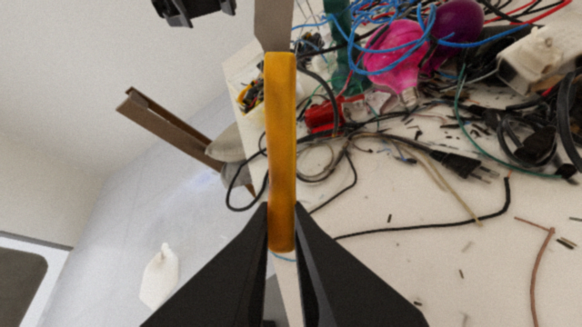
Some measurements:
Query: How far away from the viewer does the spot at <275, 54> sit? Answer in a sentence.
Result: The estimated depth of the spot at <275, 54> from the camera is 8.3 cm.
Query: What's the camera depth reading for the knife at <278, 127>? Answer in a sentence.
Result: From where the picture was taken, the knife at <278, 127> is about 9.1 cm away.
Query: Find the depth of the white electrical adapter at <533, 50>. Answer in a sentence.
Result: Along the camera's viewing axis, the white electrical adapter at <533, 50> is 20.4 cm out.
